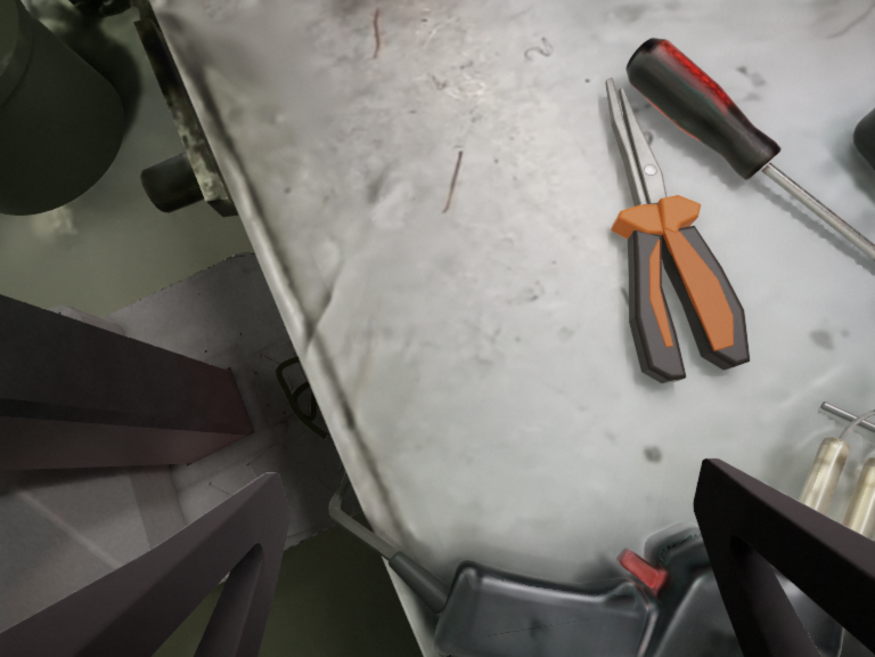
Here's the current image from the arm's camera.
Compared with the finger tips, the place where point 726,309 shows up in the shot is higher.
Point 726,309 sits 21.1 cm from the gripper's fingertips.
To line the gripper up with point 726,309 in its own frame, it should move 13.2 cm right and 2.9 cm down.
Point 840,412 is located 24.5 cm from the end effector's fingertips.
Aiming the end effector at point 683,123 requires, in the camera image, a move up.
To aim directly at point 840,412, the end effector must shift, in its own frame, down.
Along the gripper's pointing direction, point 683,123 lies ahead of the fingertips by 23.9 cm.
